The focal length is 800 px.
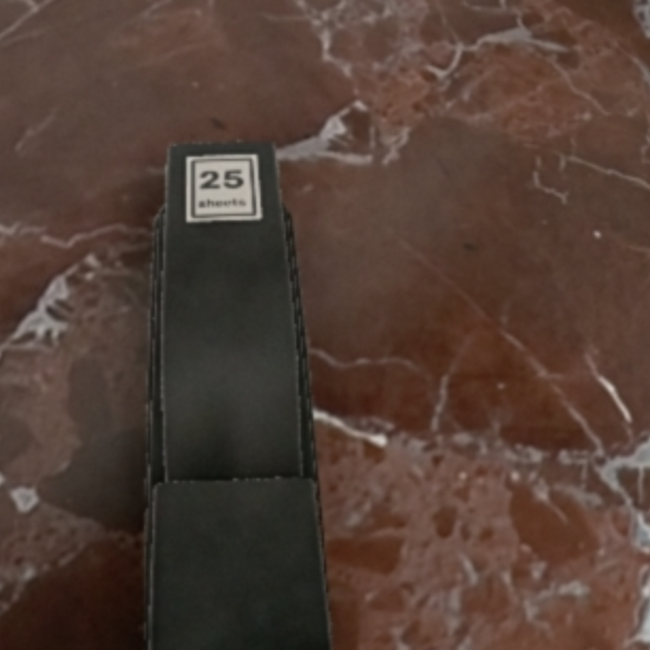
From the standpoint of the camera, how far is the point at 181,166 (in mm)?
166

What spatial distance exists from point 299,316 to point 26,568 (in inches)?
3.31

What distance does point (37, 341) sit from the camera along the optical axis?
0.594 ft

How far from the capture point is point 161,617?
0.11 meters

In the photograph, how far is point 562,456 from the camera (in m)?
0.18

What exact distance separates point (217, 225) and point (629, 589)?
0.400ft

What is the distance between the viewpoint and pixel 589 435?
18.3cm

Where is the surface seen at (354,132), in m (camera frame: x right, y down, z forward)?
(0.009, -0.054, 0.220)

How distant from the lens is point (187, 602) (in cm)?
11.1

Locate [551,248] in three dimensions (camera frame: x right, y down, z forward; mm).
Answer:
(61, -21, 207)

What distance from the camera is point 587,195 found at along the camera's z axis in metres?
0.22

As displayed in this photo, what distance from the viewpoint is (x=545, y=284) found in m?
0.20

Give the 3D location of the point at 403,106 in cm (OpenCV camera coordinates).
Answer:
(2.4, -6.4, 22.6)

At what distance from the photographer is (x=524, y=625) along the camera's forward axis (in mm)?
161
